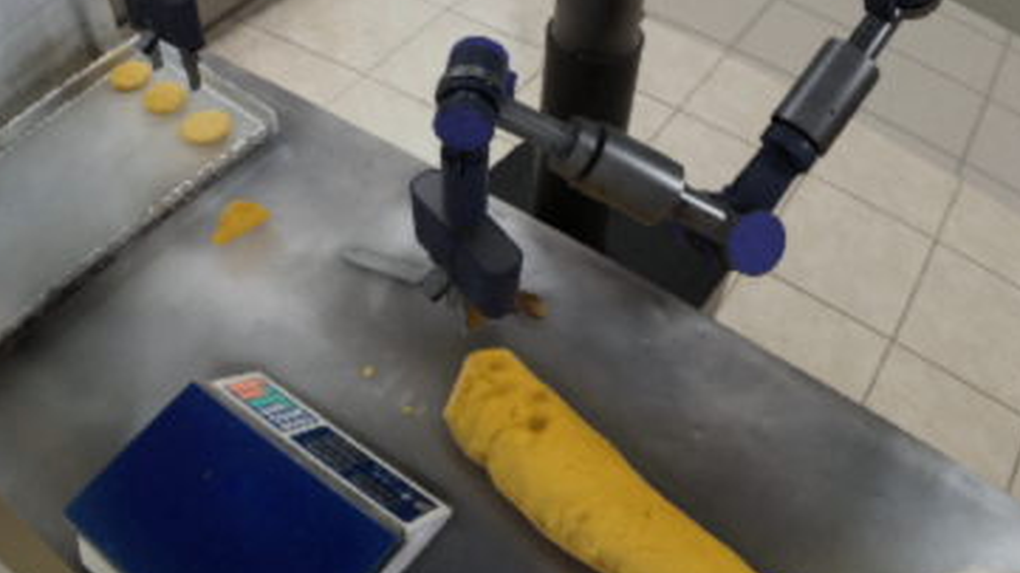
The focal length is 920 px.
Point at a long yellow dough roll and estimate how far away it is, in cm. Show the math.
Location: (574, 458)
Endpoints: (579, 558), (644, 482)
Span in the image = √((644 − 579)² + (558 − 482)²) = 100 px
Real span ≈ 11.9 cm
Distance from the camera = focal length × real span ÷ span in the image = 920 × 11.9 ÷ 100 = 109.5 cm
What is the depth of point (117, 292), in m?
1.24
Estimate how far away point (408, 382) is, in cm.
117.8
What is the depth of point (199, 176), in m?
1.29
